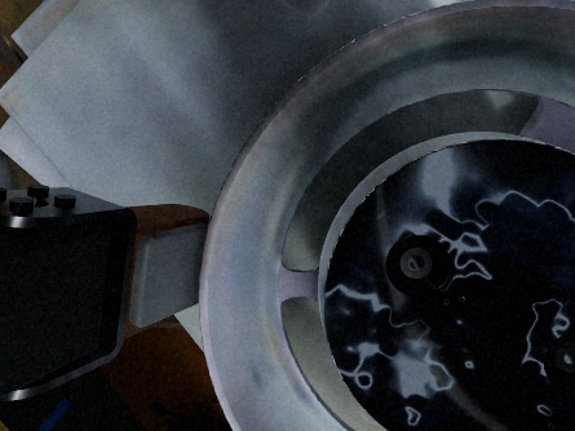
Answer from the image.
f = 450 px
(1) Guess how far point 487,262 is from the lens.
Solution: 10.7 cm
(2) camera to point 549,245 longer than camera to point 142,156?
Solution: No
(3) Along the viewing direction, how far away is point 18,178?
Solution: 26.0 cm
